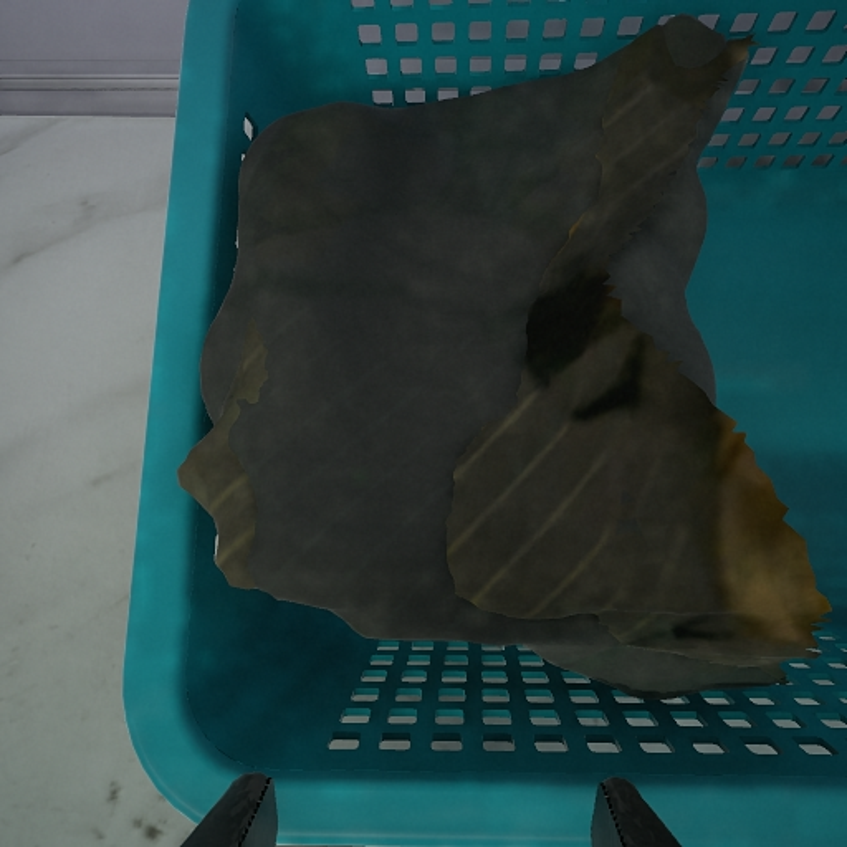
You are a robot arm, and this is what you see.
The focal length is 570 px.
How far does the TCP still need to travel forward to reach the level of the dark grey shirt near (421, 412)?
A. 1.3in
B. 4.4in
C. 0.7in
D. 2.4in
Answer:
D
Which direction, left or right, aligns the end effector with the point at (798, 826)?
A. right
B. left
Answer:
A
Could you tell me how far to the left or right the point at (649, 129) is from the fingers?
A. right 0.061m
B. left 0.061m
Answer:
A
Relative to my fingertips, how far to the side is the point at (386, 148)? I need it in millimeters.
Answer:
Left 15mm
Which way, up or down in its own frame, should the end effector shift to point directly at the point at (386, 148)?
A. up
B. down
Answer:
A
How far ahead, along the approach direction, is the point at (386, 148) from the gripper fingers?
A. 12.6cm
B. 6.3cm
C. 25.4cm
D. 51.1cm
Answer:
A
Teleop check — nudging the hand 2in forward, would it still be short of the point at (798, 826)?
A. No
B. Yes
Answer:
A
